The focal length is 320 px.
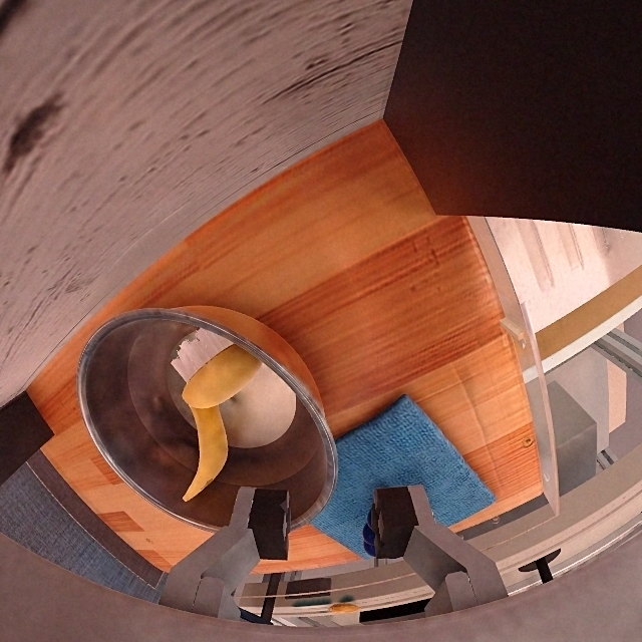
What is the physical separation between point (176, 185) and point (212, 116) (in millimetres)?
27

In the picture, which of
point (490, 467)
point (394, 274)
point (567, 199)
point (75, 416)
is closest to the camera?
point (567, 199)

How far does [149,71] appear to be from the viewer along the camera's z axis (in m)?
0.028

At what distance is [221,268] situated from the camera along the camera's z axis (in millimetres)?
134

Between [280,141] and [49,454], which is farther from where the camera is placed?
[49,454]

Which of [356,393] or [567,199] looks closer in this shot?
[567,199]

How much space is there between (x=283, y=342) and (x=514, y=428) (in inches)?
5.18

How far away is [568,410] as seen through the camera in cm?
39.1

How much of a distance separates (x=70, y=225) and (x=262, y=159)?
61mm

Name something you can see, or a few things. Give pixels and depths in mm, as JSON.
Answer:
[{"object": "yellow scrubber", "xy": [218, 374], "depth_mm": 106}]

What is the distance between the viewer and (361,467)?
0.502ft

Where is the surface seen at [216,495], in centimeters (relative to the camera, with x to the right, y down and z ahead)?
(-5.6, 9.3, 14.8)

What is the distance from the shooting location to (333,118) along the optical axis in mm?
85

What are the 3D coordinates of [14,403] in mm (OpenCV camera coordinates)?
(-253, 68, 170)

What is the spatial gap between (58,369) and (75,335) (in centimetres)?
4.2

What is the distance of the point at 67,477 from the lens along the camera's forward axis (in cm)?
21.7

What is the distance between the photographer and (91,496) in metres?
0.219

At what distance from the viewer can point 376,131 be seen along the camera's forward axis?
0.109 metres
